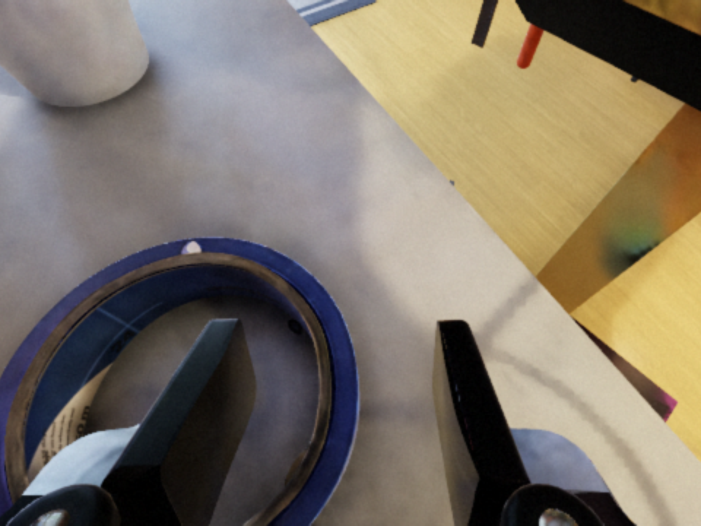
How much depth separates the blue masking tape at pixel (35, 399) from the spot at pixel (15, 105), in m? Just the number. 0.086
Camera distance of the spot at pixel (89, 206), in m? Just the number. 0.163
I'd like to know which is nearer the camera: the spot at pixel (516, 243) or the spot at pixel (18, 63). spot at pixel (18, 63)
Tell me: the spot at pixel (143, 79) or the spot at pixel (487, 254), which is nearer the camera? spot at pixel (487, 254)
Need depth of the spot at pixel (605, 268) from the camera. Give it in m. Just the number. 0.548
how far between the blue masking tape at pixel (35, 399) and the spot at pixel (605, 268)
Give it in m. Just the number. 0.643
